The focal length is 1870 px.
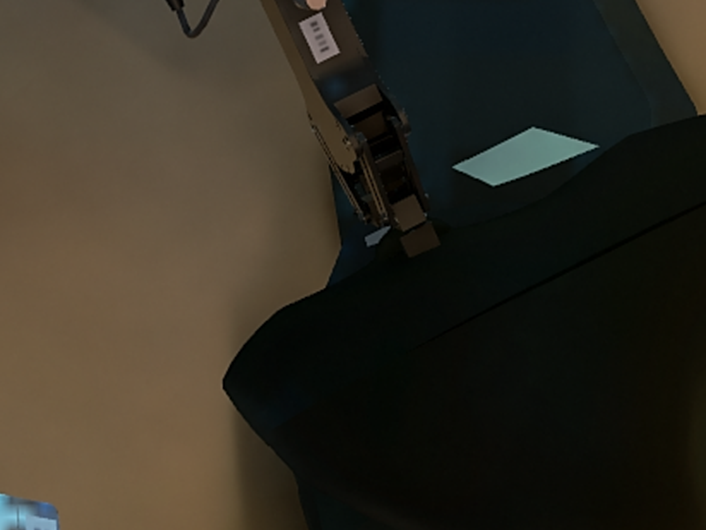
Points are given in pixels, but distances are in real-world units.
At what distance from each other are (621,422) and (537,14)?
0.896ft

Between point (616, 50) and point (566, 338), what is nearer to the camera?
point (566, 338)

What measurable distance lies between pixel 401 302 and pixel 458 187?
15.2cm

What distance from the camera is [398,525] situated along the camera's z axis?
750 millimetres

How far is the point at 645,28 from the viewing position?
36.99 inches

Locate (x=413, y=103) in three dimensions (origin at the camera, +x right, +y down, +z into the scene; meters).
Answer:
(0.030, -0.080, 0.927)

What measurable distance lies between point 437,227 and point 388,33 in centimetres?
18.8

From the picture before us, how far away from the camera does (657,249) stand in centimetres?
75.5

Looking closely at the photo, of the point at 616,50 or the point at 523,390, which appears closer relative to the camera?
the point at 523,390

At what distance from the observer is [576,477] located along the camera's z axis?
29.36 inches

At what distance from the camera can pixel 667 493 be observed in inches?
29.52

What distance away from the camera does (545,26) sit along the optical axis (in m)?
0.94

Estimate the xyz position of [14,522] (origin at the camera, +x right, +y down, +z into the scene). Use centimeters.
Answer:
(-7.6, 5.7, 42.1)

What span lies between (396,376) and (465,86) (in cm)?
23.0

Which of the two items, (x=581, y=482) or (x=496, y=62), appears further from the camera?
(x=496, y=62)

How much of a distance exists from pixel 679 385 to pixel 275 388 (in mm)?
164

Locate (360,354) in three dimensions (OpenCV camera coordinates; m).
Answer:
(0.003, 0.036, 0.753)

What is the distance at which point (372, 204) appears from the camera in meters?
0.80

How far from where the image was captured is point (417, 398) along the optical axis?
29.36 inches

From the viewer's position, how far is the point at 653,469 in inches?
29.50

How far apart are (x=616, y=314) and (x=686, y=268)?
3.5 centimetres
